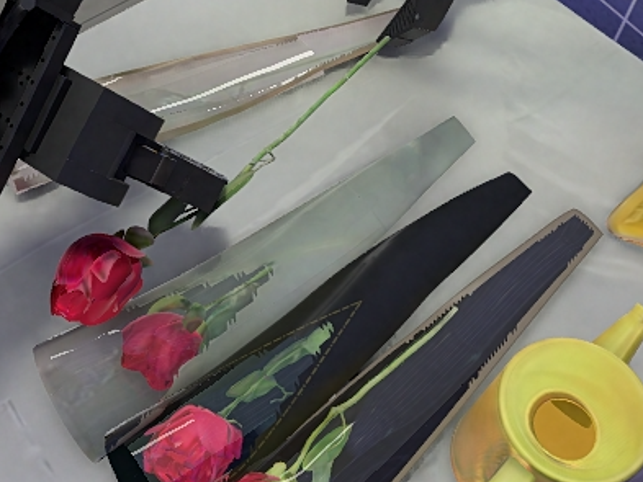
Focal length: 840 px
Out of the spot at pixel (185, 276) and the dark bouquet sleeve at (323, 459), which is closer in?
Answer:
The dark bouquet sleeve at (323, 459)
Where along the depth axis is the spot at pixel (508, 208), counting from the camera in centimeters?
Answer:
About 73.4 centimeters
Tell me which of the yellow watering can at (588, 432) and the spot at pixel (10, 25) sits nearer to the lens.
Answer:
The spot at pixel (10, 25)
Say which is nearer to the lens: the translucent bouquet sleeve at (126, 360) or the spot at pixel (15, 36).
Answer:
The spot at pixel (15, 36)
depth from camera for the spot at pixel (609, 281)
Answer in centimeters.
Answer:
About 70.9 centimeters
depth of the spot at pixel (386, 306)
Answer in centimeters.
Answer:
About 65.3 centimeters
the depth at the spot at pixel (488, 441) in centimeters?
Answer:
About 53.7 centimeters
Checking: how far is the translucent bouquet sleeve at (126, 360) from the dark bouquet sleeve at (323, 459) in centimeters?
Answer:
About 14.8 centimeters
